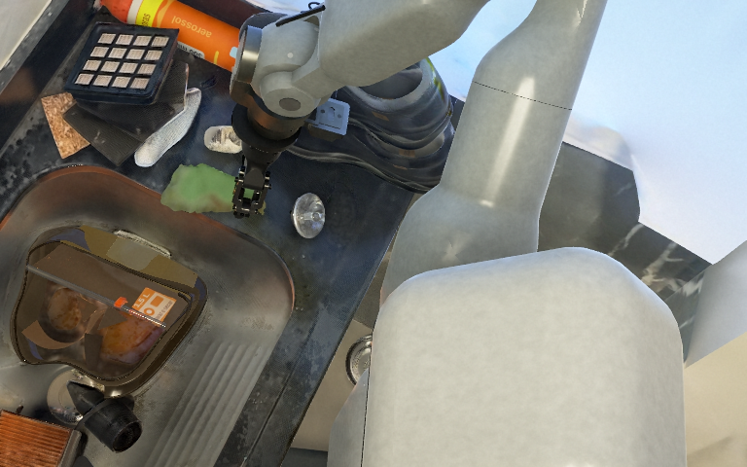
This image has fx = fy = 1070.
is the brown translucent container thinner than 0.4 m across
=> Yes
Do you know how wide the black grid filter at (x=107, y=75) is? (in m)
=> 0.12
